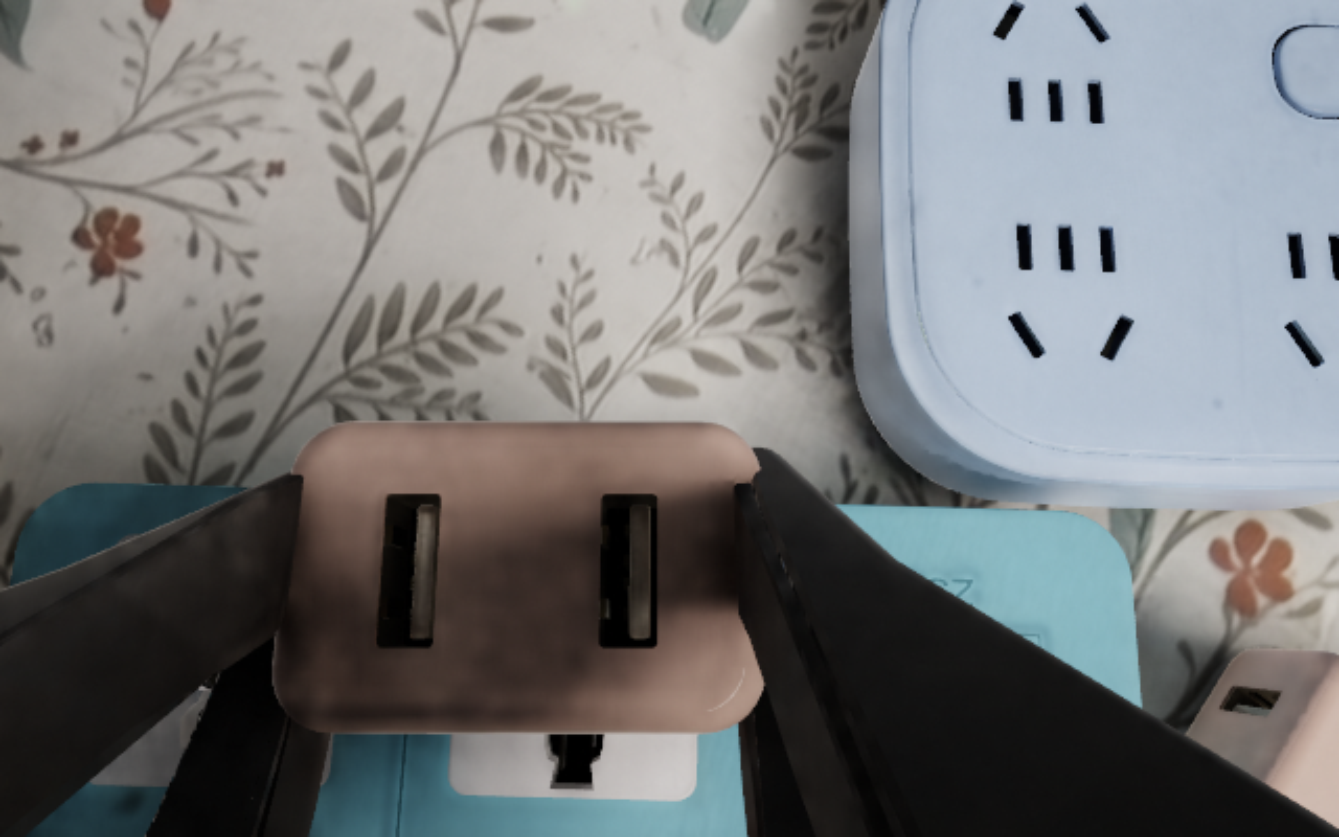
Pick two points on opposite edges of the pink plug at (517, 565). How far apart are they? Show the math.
Real span ≈ 2.6 cm
Endpoints: (517, 421), (517, 734)
Span in the image = 734 - 421 = 313 px
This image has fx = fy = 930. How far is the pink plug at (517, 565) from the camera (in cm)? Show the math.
Distance from the camera = focal length * real span / span in the image = 930 * 2.6 / 313 = 7.7 cm
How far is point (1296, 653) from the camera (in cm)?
14.3
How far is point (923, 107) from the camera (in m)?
0.148
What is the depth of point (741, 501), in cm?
7.2
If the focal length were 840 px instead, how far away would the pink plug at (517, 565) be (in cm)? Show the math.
Distance from the camera = focal length * real span / span in the image = 840 * 2.6 / 313 = 7.0 cm
